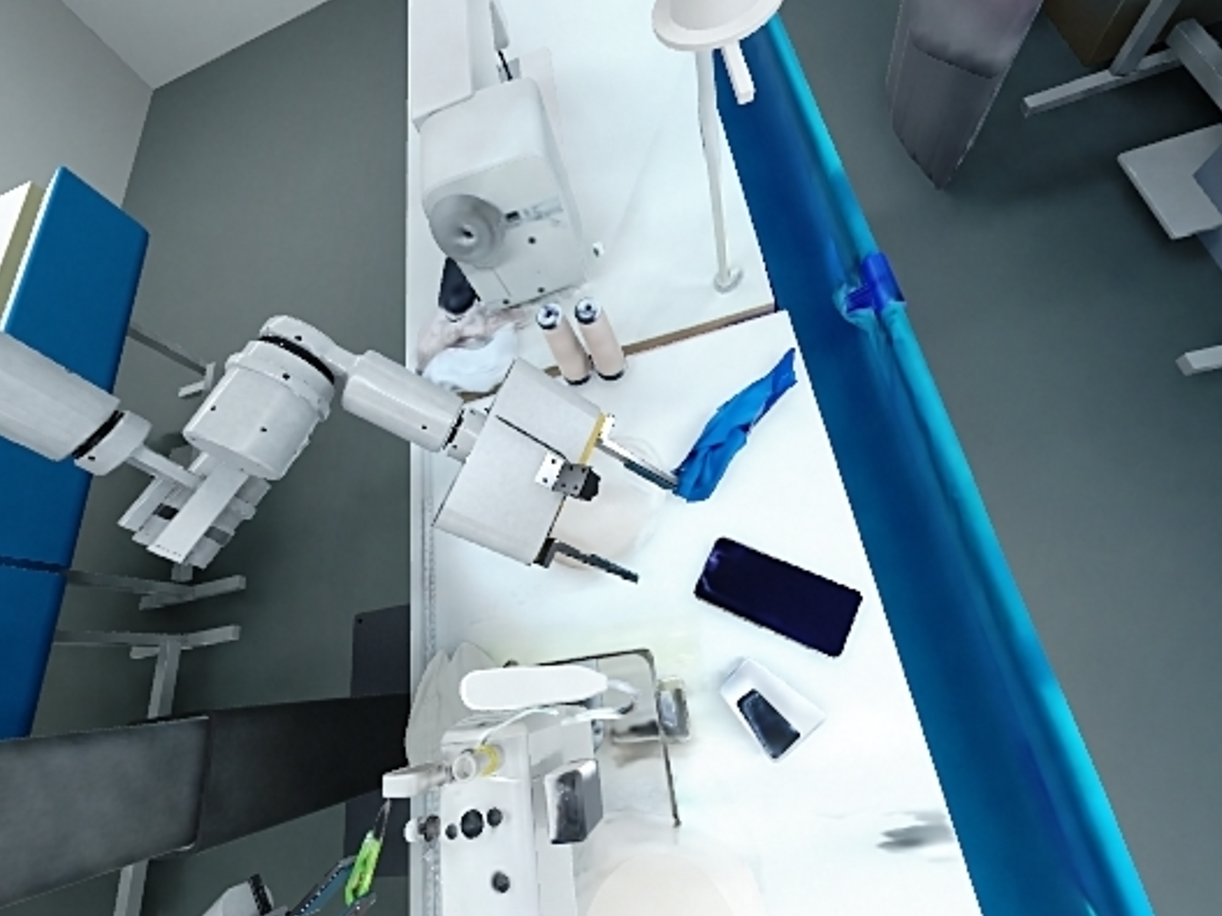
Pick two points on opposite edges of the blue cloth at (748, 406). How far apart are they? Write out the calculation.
True size ≈ 22.1 cm
Endpoints: (681, 496), (792, 348)
Size in pixels = √((792 - 681)² + (496 - 348)²) = 185 px
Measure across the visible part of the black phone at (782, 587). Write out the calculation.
True size ≈ 7.7 cm
Endpoints: (764, 630), (794, 563)
Size in pixels = √((794 - 764)² + (630 - 563)²) = 73 px
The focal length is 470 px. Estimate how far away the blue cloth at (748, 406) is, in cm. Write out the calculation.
Distance = focal length × true size / size in pixels = 470 × 22.1 / 185 = 56.1 cm
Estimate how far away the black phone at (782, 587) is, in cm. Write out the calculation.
Distance = focal length × true size / size in pixels = 470 × 7.7 / 73 = 49.6 cm
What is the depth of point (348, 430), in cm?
178.0
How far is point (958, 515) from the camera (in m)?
0.491
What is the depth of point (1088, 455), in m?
1.133
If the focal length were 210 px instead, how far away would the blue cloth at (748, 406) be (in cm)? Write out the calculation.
Distance = focal length × true size / size in pixels = 210 × 22.1 / 185 = 25.1 cm
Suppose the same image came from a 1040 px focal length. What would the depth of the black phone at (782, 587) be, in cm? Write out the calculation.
Distance = focal length × true size / size in pixels = 1040 × 7.7 / 73 = 109.7 cm
